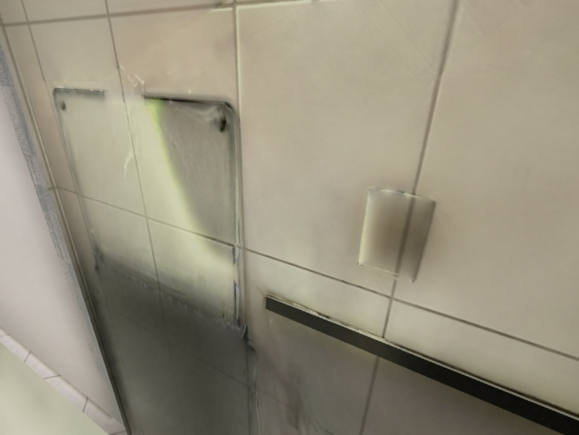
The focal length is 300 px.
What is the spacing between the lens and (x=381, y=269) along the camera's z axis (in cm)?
41.6

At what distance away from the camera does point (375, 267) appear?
41.9 centimetres
